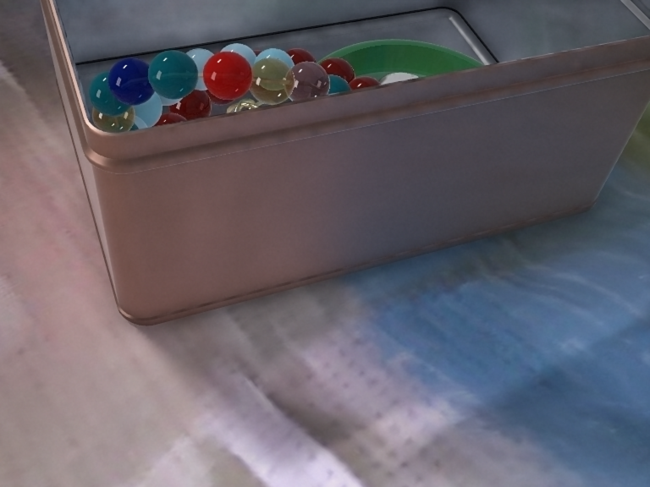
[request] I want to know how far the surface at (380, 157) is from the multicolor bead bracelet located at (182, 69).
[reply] The distance is about 5.5 cm.
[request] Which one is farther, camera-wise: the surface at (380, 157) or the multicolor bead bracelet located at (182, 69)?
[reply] The surface at (380, 157).
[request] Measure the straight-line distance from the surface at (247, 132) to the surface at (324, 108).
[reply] About 1.7 cm, straight-line.
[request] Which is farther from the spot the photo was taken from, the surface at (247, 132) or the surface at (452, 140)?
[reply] The surface at (452, 140) is deeper.
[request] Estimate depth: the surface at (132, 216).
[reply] Close to 16.6 cm.
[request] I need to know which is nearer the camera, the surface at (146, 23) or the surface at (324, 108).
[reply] The surface at (324, 108), by the look of it.
